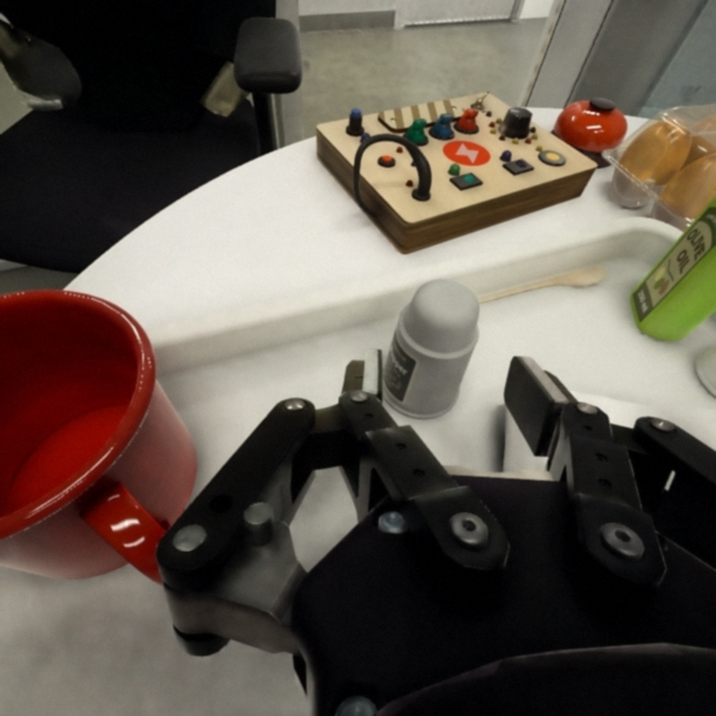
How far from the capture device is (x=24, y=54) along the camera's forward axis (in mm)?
752

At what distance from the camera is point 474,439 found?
8.37 inches

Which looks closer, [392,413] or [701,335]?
[392,413]

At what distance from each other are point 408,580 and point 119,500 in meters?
0.10

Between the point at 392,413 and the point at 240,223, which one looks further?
the point at 240,223

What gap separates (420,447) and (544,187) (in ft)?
1.02

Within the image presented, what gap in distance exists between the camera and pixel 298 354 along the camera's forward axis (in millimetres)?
236

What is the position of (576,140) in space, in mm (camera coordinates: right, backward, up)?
(205, -382, 204)

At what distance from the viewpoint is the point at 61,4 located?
2.452ft

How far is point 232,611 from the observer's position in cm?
7.2

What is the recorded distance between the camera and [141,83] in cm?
84.4

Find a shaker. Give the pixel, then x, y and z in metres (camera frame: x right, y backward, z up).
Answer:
(446, 323), at (0.036, -0.168, 0.014)

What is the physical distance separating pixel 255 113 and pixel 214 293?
60.6 cm

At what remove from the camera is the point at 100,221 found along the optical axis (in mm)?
715

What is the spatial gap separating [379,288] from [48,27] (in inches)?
38.39

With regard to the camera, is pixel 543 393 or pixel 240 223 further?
pixel 240 223

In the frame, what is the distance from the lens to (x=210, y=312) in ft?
0.84

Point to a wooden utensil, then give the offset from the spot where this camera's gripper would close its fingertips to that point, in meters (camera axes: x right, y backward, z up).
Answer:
(592, 277), offset (0.132, -0.120, 0.063)

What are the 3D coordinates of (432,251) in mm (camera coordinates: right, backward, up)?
(56, -307, 80)
